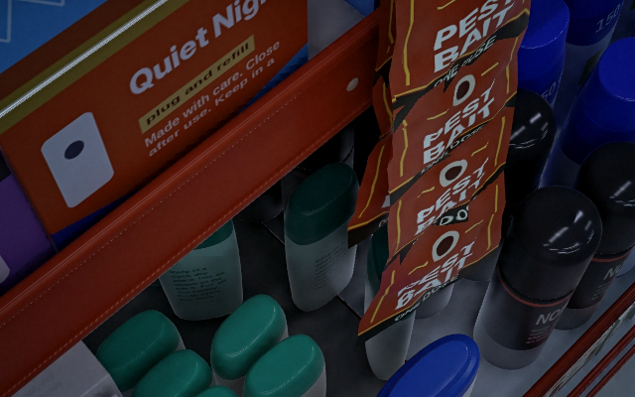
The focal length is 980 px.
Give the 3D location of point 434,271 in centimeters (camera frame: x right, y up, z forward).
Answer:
(5.7, -3.5, 47.7)

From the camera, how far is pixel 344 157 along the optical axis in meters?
0.58

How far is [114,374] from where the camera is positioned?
52.5cm

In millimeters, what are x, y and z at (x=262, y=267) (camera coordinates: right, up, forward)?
(-38, -48, 682)

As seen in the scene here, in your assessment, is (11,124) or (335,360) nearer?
(11,124)

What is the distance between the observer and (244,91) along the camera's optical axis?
333mm

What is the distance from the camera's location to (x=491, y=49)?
36.0 cm

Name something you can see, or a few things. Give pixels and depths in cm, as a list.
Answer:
- black capped bottle (544, 287): 52.6 cm

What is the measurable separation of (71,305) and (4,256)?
4.0 centimetres

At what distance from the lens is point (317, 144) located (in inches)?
15.05

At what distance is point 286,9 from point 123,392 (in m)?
0.30

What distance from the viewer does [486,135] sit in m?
0.41

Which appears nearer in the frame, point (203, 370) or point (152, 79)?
point (152, 79)

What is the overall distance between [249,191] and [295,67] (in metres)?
0.05

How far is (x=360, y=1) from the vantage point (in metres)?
0.37

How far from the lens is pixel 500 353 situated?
2.041ft

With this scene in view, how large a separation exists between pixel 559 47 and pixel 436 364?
19.6 centimetres
